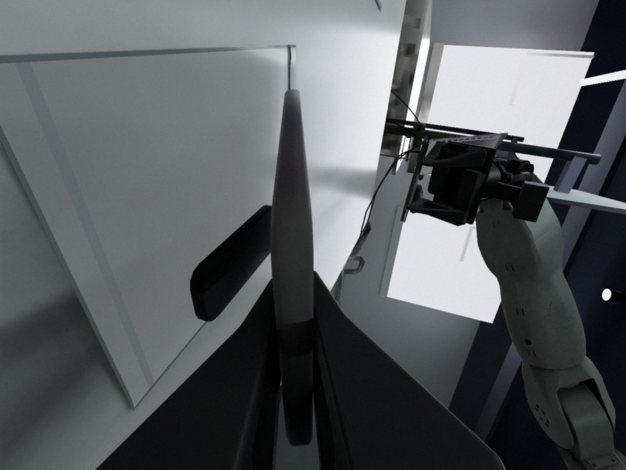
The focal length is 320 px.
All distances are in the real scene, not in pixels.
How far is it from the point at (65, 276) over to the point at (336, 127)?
41.7 centimetres

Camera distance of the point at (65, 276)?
12.6 centimetres

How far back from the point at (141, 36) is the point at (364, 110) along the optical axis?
53.8 centimetres

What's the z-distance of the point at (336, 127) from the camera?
47.7 centimetres

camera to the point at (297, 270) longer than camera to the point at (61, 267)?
nope

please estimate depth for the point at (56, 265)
12.1 centimetres

